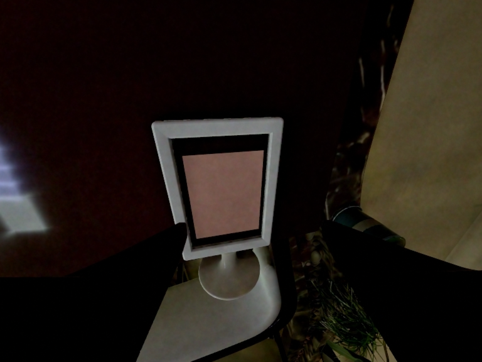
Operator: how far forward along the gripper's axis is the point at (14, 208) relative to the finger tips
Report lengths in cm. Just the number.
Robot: 4.5
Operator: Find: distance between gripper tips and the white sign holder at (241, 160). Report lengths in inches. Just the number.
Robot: 3.3
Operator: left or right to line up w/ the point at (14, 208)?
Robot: left
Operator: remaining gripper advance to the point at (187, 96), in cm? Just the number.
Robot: 5.8
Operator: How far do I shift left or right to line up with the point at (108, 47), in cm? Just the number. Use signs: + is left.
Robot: 10.1
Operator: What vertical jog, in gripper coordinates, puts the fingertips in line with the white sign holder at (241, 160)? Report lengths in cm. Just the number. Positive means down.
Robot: -3.3
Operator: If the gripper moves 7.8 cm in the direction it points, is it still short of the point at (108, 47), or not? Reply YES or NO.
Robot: NO
